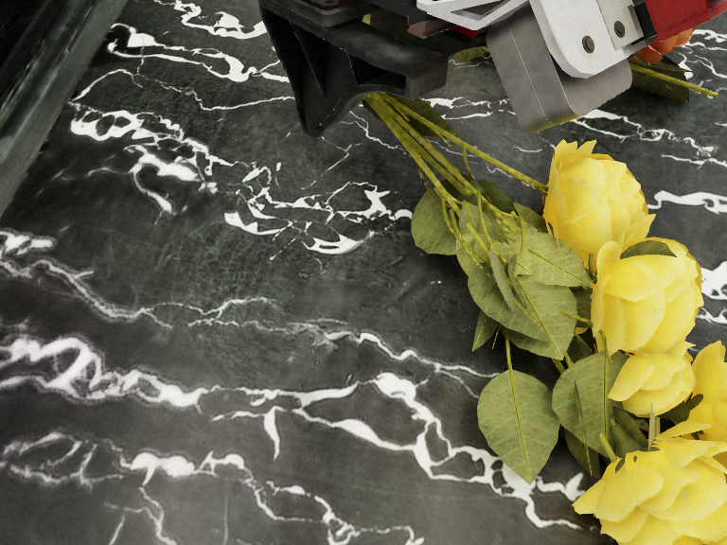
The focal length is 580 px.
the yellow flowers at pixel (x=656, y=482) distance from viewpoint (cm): 22.3
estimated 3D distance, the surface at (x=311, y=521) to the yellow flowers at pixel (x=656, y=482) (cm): 14.7
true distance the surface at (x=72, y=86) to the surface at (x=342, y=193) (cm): 21.0
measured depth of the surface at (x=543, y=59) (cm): 19.4
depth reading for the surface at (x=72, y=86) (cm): 40.1
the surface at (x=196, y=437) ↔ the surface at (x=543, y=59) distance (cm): 22.6
